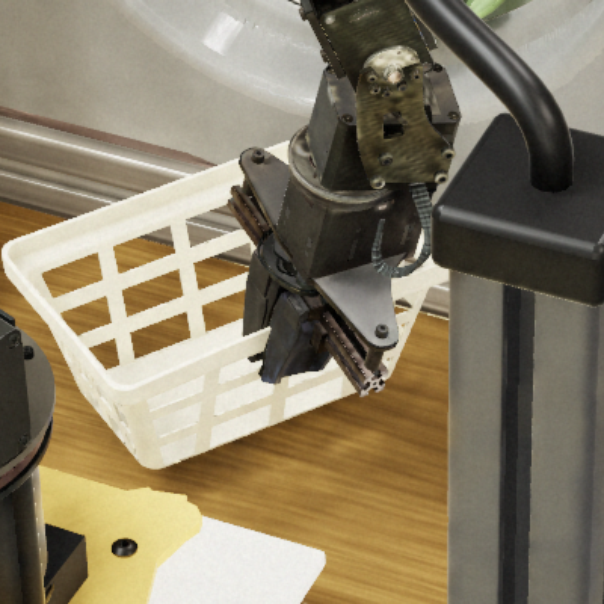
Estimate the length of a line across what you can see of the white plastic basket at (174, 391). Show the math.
True size ≈ 10.1 cm
Edges: (114, 202), (235, 439)
Size in the image = sqrt((235 - 114)^2 + (439 - 202)^2) = 266 px
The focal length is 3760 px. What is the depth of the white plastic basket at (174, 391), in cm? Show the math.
Distance = focal length * true size / size in the image = 3760 * 10.1 / 266 = 142.8 cm
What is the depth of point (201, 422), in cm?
139.5
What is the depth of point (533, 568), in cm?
97.2
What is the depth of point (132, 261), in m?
1.531
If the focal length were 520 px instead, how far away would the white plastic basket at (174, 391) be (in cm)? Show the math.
Distance = focal length * true size / size in the image = 520 * 10.1 / 266 = 19.7 cm
